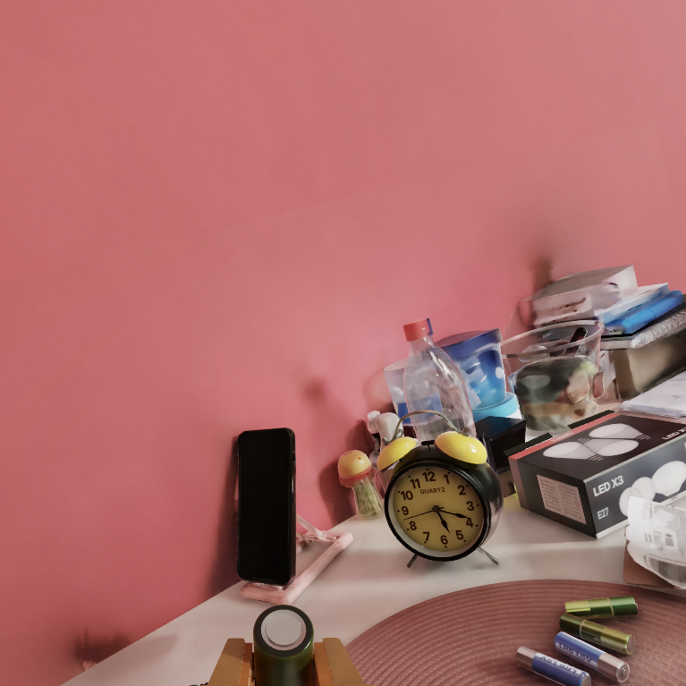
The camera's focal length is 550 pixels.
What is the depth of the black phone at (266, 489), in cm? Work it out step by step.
Real size ≈ 17.7 cm
Edges: (266, 429), (266, 583)
Apparent size = 583 - 429 = 154 px
Depth = focal length × real size / apparent size = 550 × 17.7 / 154 = 63.2 cm
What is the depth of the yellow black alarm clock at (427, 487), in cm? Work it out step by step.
Real size ≈ 11.2 cm
Edges: (386, 489), (500, 486)
Apparent size = √((500 - 386)² + (489 - 486)²) = 114 px
Depth = focal length × real size / apparent size = 550 × 11.2 / 114 = 54.0 cm
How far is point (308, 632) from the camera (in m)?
0.13
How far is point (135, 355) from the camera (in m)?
0.64
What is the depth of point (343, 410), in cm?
77.5
